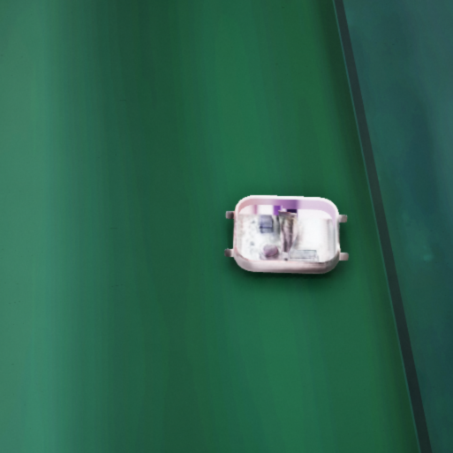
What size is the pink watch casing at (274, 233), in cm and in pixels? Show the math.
Real size ≈ 4.6 cm
Opposite edges: (233, 232), (339, 236)
Size in pixels = √((339 - 233)² + (236 - 232)²) = 106 px
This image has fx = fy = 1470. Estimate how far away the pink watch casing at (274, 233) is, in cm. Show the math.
Depth = focal length · real size / size in pixels = 1470 · 4.6 / 106 = 63.8 cm
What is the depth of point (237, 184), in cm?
66.4
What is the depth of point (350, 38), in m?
0.73
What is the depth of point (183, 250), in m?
0.64
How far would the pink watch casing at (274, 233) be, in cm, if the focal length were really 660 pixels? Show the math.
Depth = focal length · real size / size in pixels = 660 · 4.6 / 106 = 28.6 cm
